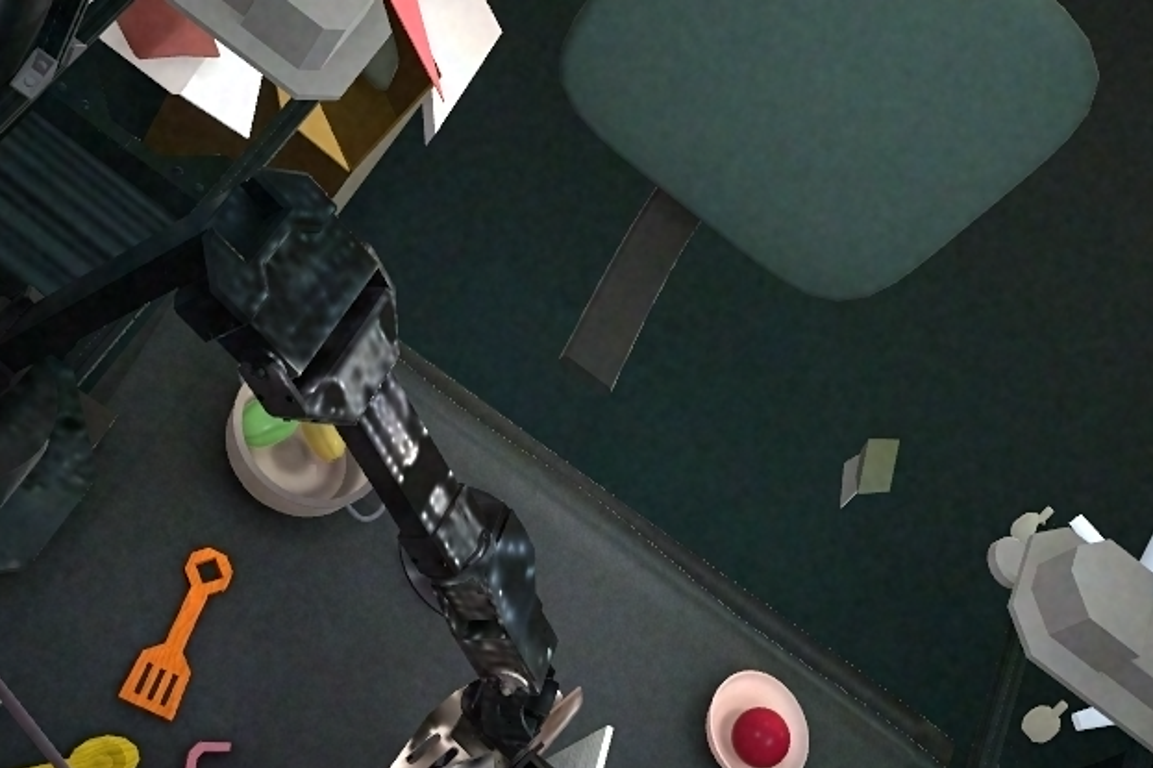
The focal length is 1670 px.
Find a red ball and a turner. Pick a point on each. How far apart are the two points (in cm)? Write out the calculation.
Red ball: at (756, 733), depth ≈ 139.8 cm
Turner: at (158, 678), depth ≈ 119.8 cm
Difference across the image ≈ 45.0 cm
Depth difference = 139.8 - 119.8 = 20.0 cm
Straight-line distance = √(difference across the image² + depth difference²) = √(45.0² + 20.0²) = 49.2 cm
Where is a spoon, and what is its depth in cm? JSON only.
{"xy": [113, 755], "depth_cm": 116.1}
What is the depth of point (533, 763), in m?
1.120
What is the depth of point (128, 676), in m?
1.188
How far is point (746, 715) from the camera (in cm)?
141.2
